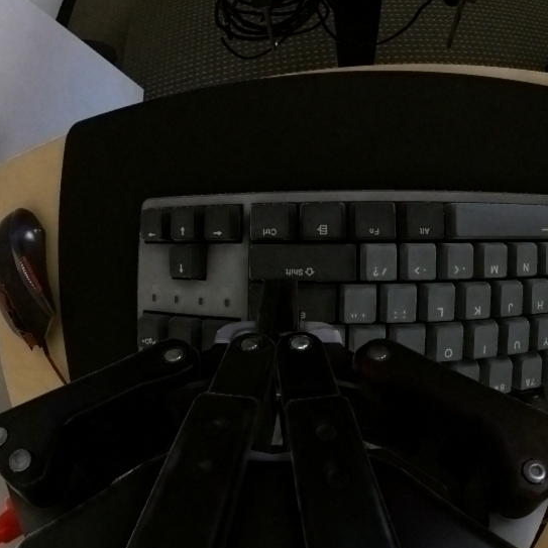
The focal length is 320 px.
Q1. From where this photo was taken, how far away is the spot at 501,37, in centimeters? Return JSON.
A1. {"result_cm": 72.0}

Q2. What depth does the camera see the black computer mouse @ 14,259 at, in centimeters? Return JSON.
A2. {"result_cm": 18.6}

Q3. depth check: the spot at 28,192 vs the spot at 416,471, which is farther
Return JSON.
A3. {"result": "spot at 28,192"}

